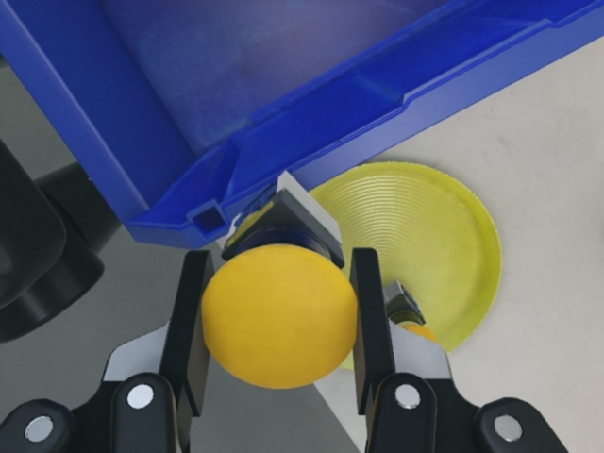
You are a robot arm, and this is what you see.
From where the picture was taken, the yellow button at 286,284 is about 12.0 cm away.
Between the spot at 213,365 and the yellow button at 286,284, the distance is 127.7 cm.
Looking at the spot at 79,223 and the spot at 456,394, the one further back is the spot at 79,223.
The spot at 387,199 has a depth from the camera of 40.6 cm.
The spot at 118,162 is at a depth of 30.1 cm.
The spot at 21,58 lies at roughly 27.9 cm from the camera.
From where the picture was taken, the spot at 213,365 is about 132.7 cm away.
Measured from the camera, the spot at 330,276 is 12.1 cm away.
